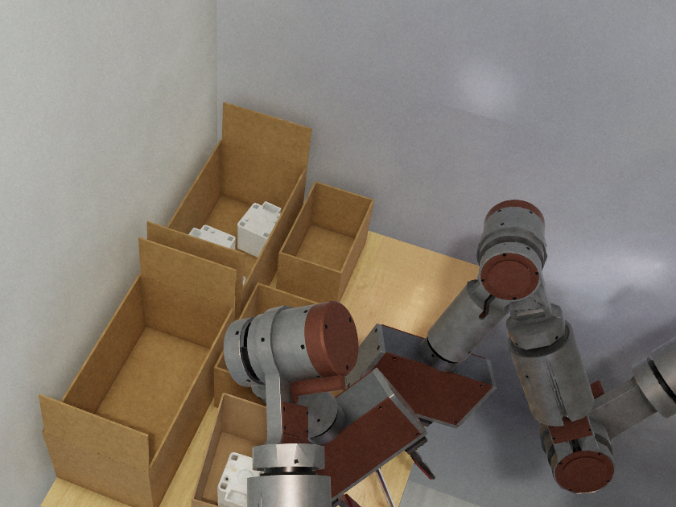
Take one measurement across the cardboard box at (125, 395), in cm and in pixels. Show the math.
Actual size ~ 34.0 cm
Edges: (80, 486), (196, 255)
Size in the image = sqrt((196 - 80)**2 + (486 - 255)**2) = 258 px
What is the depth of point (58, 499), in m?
1.214
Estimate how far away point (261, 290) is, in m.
1.317
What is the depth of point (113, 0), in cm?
97.8
